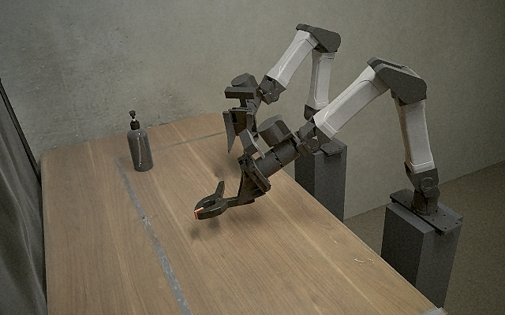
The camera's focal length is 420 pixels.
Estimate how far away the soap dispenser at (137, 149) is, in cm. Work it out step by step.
Actual size: about 6.8 cm
Edge pixels: (130, 151), (150, 147)
Size in pixels = sqrt((150 - 130)^2 + (151 - 147)^2) = 20 px
Distance from the camera = focal length * actual size / size in pixels = 420 * 6.8 / 20 = 142.8 cm
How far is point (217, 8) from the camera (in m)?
1.697
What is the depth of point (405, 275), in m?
1.180
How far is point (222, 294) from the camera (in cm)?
92.6
